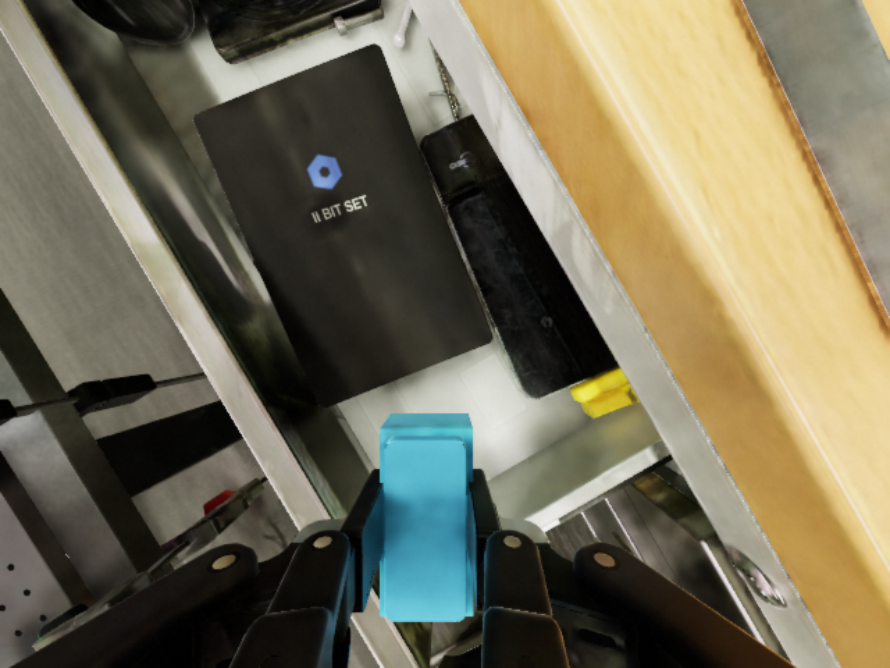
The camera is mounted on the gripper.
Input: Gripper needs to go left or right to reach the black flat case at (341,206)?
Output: Pretty sure it's left.
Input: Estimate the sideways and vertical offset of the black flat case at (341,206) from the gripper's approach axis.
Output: Go 60mm to the left and 142mm up.
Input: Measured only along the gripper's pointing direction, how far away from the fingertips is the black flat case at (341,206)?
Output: That'd be 76mm.
